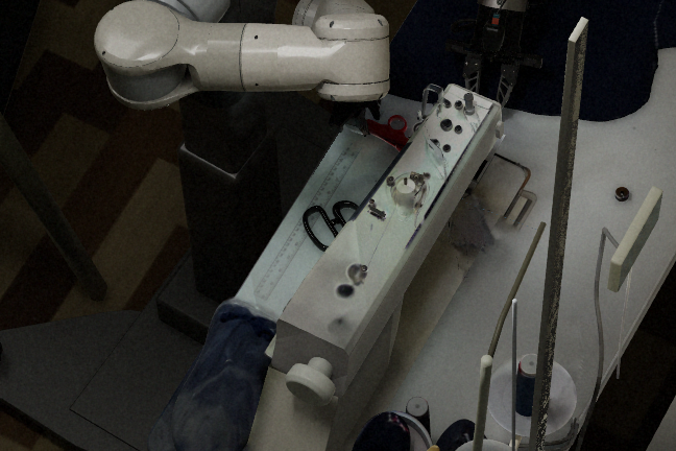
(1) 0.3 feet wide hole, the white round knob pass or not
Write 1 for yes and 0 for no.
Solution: 1
